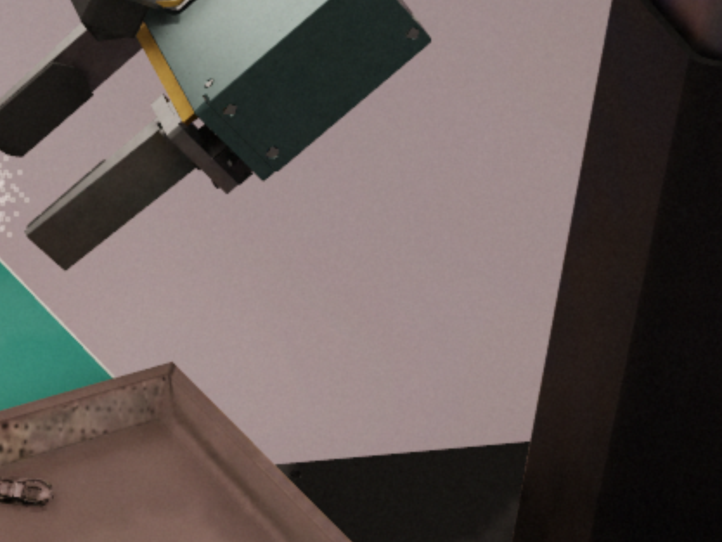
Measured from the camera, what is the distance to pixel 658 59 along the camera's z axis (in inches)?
60.52

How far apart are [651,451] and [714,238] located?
16.5 centimetres

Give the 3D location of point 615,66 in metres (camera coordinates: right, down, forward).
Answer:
(0.163, -0.131, 1.599)

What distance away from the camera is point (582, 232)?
166.8cm

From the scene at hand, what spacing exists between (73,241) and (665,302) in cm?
70.3

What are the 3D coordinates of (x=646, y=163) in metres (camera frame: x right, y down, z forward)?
(0.179, -0.067, 1.564)

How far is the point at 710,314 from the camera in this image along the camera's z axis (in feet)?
5.235

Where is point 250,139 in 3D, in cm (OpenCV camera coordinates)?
(-4.1, -4.9, 91.4)

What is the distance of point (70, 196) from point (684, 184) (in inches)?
26.52

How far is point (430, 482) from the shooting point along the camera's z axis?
201.1cm

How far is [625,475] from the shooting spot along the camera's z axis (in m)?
1.653

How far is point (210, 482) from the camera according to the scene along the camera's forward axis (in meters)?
1.189

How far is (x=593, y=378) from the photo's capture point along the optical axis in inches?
65.66

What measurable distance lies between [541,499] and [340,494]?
0.258 m

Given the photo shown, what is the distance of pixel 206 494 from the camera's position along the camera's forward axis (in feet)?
3.873

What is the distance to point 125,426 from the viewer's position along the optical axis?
3.993 ft
